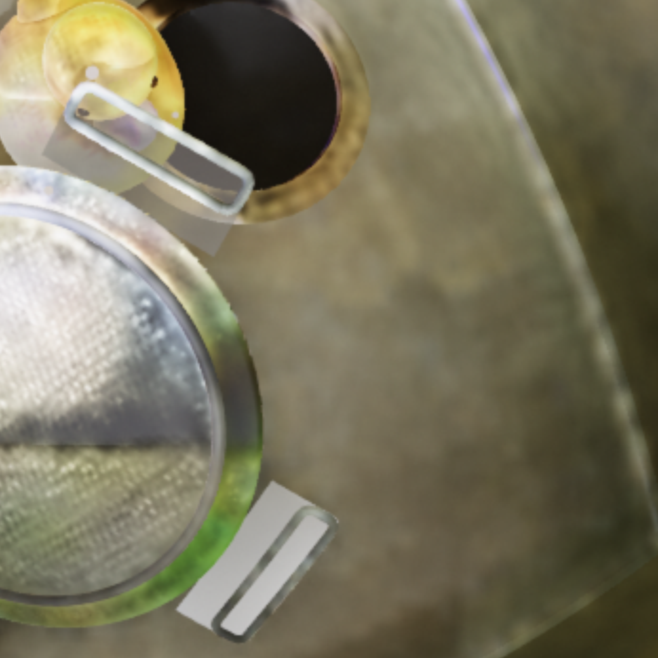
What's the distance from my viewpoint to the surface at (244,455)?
~7.6 inches
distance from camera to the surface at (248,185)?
~7.0 inches
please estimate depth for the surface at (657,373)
~10.3 inches
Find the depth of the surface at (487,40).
~10.7 inches
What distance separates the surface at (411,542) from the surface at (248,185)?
~6.1 inches
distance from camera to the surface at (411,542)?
~10.3 inches
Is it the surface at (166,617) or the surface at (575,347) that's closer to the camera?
the surface at (166,617)
